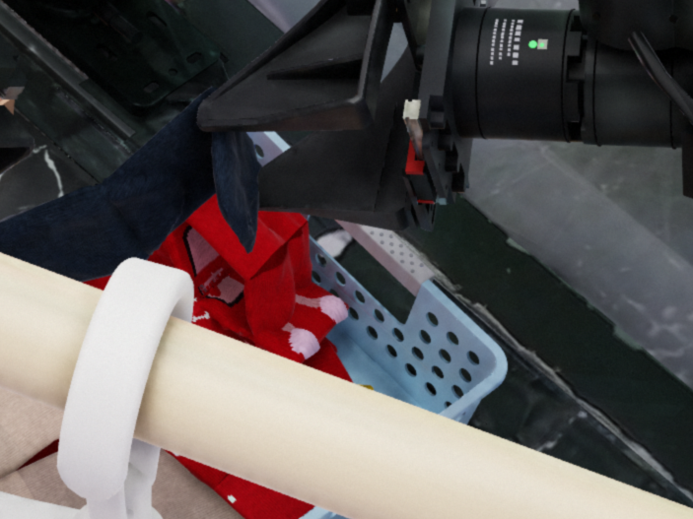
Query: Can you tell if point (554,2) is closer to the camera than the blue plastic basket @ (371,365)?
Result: No
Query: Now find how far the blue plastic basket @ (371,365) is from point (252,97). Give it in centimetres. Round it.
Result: 29
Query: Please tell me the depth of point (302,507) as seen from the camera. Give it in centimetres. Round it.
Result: 106
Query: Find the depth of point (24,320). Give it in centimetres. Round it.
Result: 45
